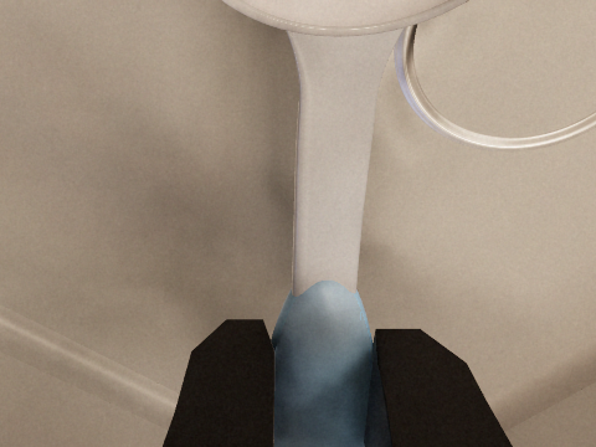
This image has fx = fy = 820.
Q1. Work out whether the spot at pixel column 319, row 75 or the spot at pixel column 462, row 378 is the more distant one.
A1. spot at pixel column 462, row 378

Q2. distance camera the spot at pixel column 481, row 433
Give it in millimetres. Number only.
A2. 104

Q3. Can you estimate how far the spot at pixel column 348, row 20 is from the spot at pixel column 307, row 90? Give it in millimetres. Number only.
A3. 9

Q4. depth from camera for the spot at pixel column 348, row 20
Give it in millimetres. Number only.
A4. 86

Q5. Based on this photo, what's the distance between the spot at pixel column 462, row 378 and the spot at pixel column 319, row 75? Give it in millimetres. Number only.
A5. 48

